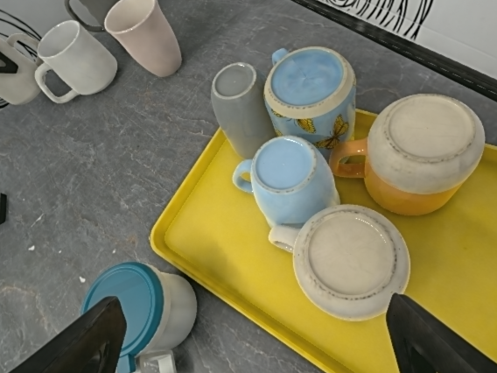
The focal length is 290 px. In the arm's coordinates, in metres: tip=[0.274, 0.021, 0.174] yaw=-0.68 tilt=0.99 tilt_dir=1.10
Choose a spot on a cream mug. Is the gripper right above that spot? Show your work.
Cream mug: at (340, 241)
Spot straight below the gripper: (316, 315)
Offset right in the image ≈ 0.032 m
Offset up in the image ≈ 0.050 m
Image right, in the arm's axes = (cos(yaw), sin(yaw)) = (cos(-0.68), sin(-0.68)) = (0.778, -0.629)
Image up, in the arm's axes = (-sin(yaw), cos(yaw)) = (0.629, 0.778)
Move = offset right × image right + offset up × image up = 0.032 × (0.778, -0.629) + 0.050 × (0.629, 0.778) = (0.056, 0.019) m
Target = tip + move = (0.274, 0.021) + (0.056, 0.019) = (0.330, 0.040) m
Distance to move = √(0.056² + 0.019²) = 0.059 m
Lined up (within 0.02 m)? 0.059 ≥ 0.02, so no
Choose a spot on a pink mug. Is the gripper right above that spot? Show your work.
Pink mug: at (142, 36)
Spot straight below the gripper: (316, 315)
Offset right in the image ≈ -0.204 m
Offset up in the image ≈ 0.367 m
Image right, in the arm's axes = (cos(yaw), sin(yaw)) = (cos(-0.68), sin(-0.68)) = (0.778, -0.629)
Image up, in the arm's axes = (-sin(yaw), cos(yaw)) = (0.629, 0.778)
Move = offset right × image right + offset up × image up = -0.204 × (0.778, -0.629) + 0.367 × (0.629, 0.778) = (0.072, 0.414) m
Target = tip + move = (0.274, 0.021) + (0.072, 0.414) = (0.346, 0.435) m
Distance to move = √(0.072² + 0.414²) = 0.420 m
Lined up (within 0.02 m)? 0.420 ≥ 0.02, so no
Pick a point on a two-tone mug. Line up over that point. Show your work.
Two-tone mug: at (398, 151)
Spot straight below the gripper: (316, 315)
Offset right in the image ≈ 0.085 m
Offset up in the image ≈ 0.118 m
Image right, in the arm's axes = (cos(yaw), sin(yaw)) = (cos(-0.68), sin(-0.68)) = (0.778, -0.629)
Image up, in the arm's axes = (-sin(yaw), cos(yaw)) = (0.629, 0.778)
Move = offset right × image right + offset up × image up = 0.085 × (0.778, -0.629) + 0.118 × (0.629, 0.778) = (0.140, 0.038) m
Target = tip + move = (0.274, 0.021) + (0.140, 0.038) = (0.414, 0.059) m
Distance to move = √(0.140² + 0.038²) = 0.145 m
Lined up before the move (within 0.02 m)? 0.145 ≥ 0.02, so no
